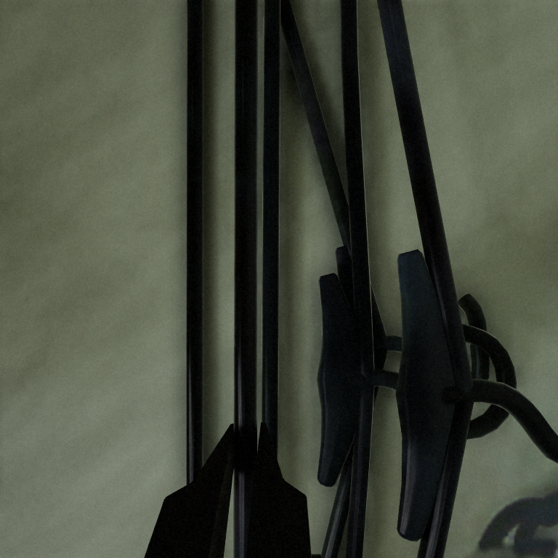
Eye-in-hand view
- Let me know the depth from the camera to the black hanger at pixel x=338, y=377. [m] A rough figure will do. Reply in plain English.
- The estimated depth of the black hanger at pixel x=338, y=377 from the camera is 0.14m.
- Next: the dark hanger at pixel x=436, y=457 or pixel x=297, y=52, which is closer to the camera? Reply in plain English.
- Out of the dark hanger at pixel x=436, y=457 and pixel x=297, y=52, closest to the camera is the dark hanger at pixel x=436, y=457.
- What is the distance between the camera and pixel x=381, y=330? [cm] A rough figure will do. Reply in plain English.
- Relative to the camera, pixel x=381, y=330 sits at a depth of 15cm.
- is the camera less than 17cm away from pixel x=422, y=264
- Yes.
